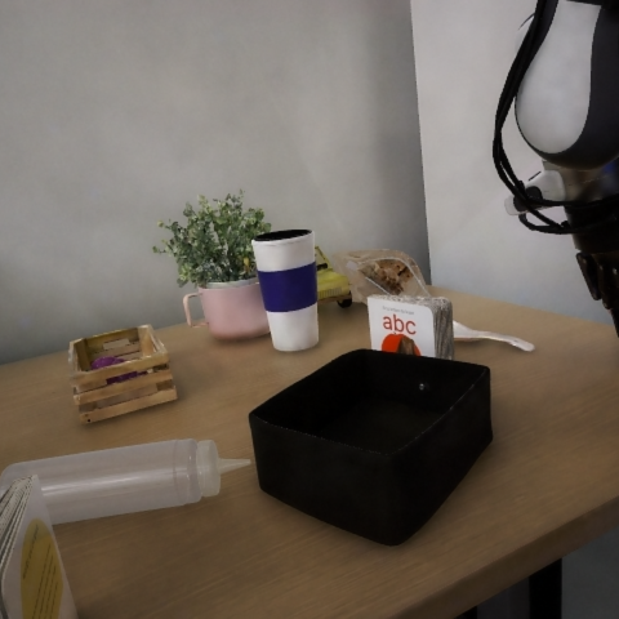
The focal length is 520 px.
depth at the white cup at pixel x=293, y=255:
69.4 cm
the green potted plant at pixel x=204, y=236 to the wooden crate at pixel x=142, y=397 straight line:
29.0 cm
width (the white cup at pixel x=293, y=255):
7.8 cm
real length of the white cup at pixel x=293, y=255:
15.9 cm
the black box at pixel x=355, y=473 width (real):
18.1 cm
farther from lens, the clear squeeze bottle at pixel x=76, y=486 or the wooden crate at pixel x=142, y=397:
The wooden crate
